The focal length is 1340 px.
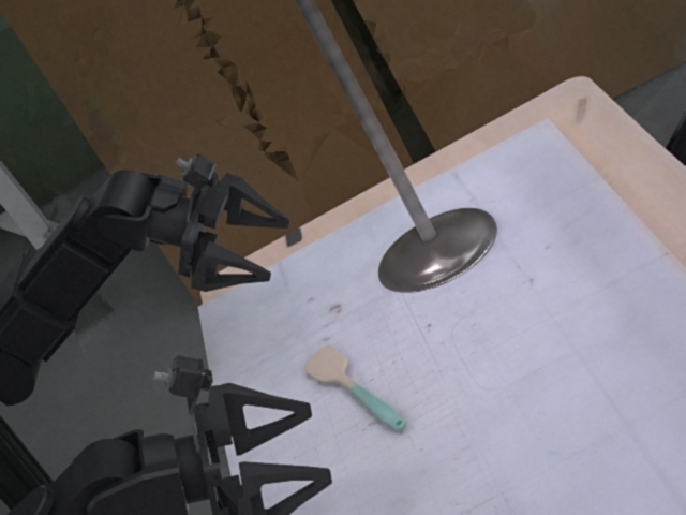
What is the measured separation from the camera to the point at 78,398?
296.2cm

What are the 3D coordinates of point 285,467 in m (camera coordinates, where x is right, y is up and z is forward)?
(-0.047, -0.170, 1.090)

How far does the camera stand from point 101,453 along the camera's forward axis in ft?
3.693

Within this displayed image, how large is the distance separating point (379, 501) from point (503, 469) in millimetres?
126

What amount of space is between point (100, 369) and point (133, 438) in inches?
75.13

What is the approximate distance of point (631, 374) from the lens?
4.094ft

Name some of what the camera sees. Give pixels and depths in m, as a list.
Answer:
- steel utensil stand (458, 248): 1.539 m
- green handled beige spatula (331, 365): 1.481 m

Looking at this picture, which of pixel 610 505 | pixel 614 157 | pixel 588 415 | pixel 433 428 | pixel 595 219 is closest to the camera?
pixel 610 505

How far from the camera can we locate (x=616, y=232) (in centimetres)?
144.2

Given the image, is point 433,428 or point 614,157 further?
point 614,157

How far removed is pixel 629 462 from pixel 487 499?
13.3 cm

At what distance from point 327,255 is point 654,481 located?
25.93 inches

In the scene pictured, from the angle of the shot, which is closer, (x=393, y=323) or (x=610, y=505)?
(x=610, y=505)

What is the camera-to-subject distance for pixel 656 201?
4.873 ft

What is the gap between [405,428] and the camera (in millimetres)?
1343

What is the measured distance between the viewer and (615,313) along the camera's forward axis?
52.40 inches

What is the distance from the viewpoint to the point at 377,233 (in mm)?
1679

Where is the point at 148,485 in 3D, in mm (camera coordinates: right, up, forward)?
(-159, -186, 1094)
